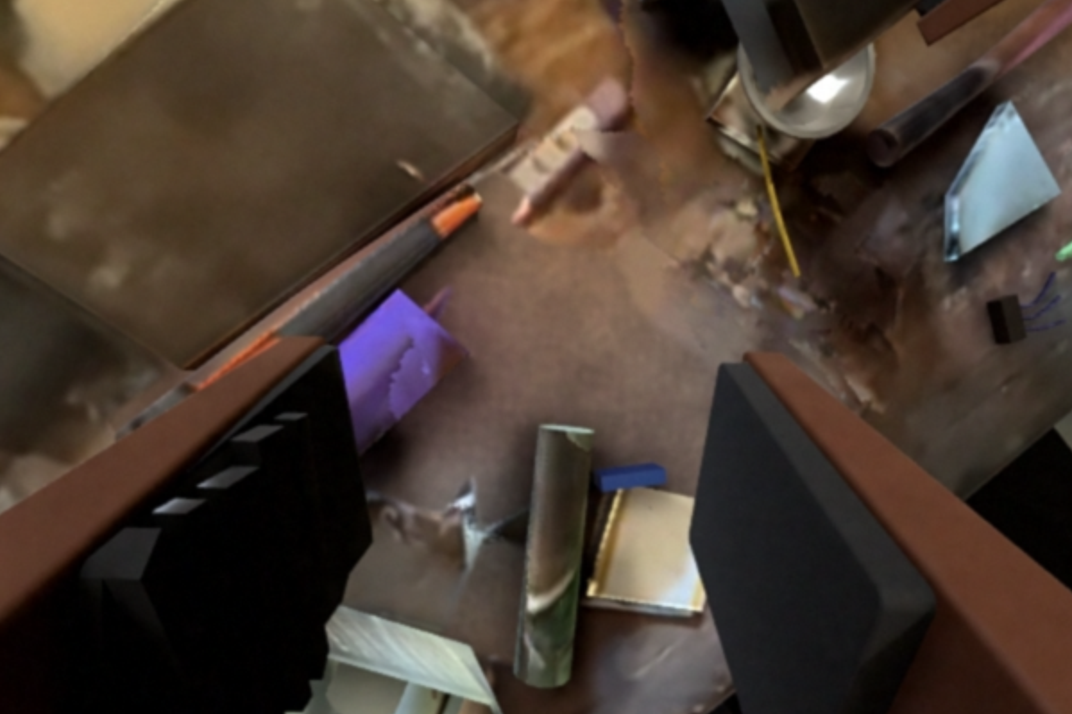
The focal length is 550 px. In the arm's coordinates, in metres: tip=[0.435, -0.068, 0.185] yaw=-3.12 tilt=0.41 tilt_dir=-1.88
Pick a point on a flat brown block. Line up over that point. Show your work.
Flat brown block: at (204, 133)
Going straight down, the gripper lands at: (502, 403)
Offset right in the image ≈ -0.068 m
Offset up in the image ≈ 0.059 m
Image right, in the arm's axes = (cos(yaw), sin(yaw)) = (cos(-3.12), sin(-3.12)) = (-1.000, -0.022)
Image up, in the arm's axes = (-sin(yaw), cos(yaw)) = (0.022, -1.000)
Move = offset right * image right + offset up * image up = -0.068 * (-1.000, -0.022) + 0.059 * (0.022, -1.000) = (0.069, -0.058) m
Target = tip + move = (0.435, -0.068) + (0.069, -0.058) = (0.504, -0.126) m
Length of the move = sqrt(0.069^2 + (-0.058)^2) = 0.090 m
Already lined up (within 0.02 m)? 0.090 >= 0.02, so no
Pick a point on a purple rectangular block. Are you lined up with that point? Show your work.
Purple rectangular block: at (408, 355)
Going straight down, the gripper lands at: (502, 403)
Offset right in the image ≈ -0.024 m
Offset up in the image ≈ 0.013 m
Image right, in the arm's axes = (cos(yaw), sin(yaw)) = (cos(-3.12), sin(-3.12)) = (-1.000, -0.022)
Image up, in the arm's axes = (-sin(yaw), cos(yaw)) = (0.022, -1.000)
Move = offset right * image right + offset up * image up = -0.024 * (-1.000, -0.022) + 0.013 * (0.022, -1.000) = (0.024, -0.012) m
Target = tip + move = (0.435, -0.068) + (0.024, -0.012) = (0.459, -0.080) m
Length of the move = sqrt(0.024^2 + (-0.012)^2) = 0.027 m
Lined up (within 0.02 m)? 0.027 >= 0.02, so no
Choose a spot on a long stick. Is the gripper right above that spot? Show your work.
Long stick: at (908, 129)
Going straight down, the gripper lands at: (502, 403)
Offset right in the image ≈ 0.109 m
Offset up in the image ≈ 0.079 m
Image right, in the arm's axes = (cos(yaw), sin(yaw)) = (cos(-3.12), sin(-3.12)) = (-1.000, -0.022)
Image up, in the arm's axes = (-sin(yaw), cos(yaw)) = (0.022, -1.000)
Move = offset right * image right + offset up * image up = 0.109 * (-1.000, -0.022) + 0.079 * (0.022, -1.000) = (-0.107, -0.081) m
Target = tip + move = (0.435, -0.068) + (-0.107, -0.081) = (0.328, -0.149) m
Length of the move = sqrt((-0.107)^2 + (-0.081)^2) = 0.134 m
Lined up (within 0.02 m)? 0.134 >= 0.02, so no
